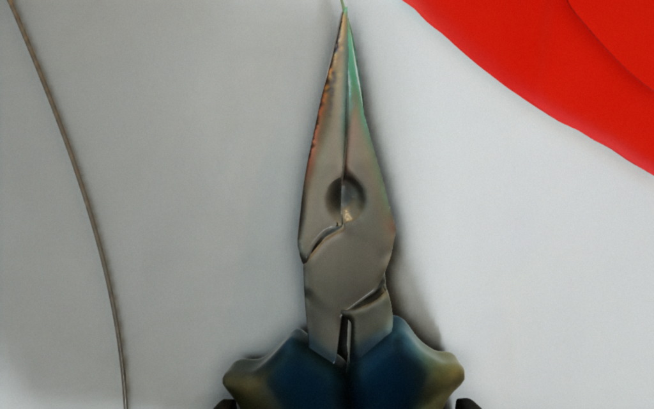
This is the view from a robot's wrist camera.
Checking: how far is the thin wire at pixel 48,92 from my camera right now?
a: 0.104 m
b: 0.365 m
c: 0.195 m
a
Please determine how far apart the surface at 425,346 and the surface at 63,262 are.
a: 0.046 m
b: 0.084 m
b
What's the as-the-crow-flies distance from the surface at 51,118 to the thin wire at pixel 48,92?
0.006 m
